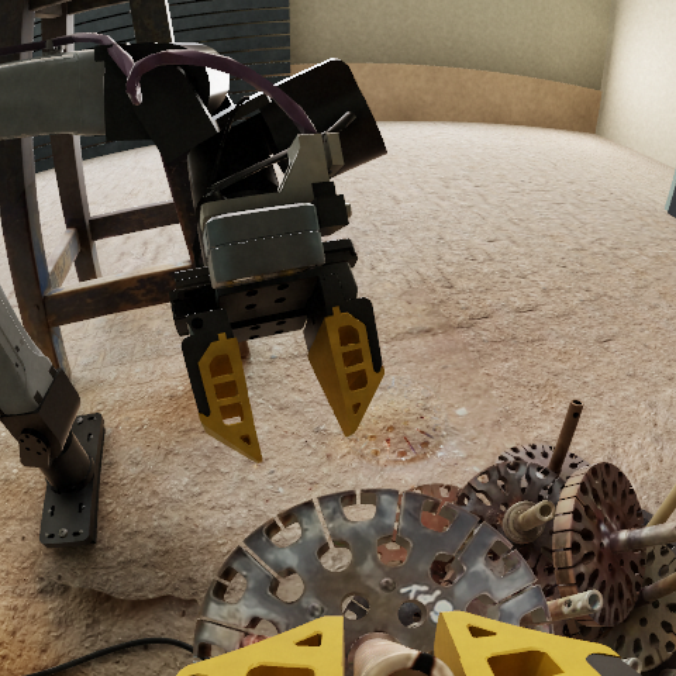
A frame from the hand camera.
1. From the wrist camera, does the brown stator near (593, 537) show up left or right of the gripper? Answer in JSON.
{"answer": "right"}
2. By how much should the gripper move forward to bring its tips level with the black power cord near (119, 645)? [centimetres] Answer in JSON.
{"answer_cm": 16.9}
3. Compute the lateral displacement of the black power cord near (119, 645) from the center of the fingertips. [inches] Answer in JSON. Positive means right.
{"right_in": -9.3}
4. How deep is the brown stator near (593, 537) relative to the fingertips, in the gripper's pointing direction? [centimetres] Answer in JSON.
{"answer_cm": 16.7}
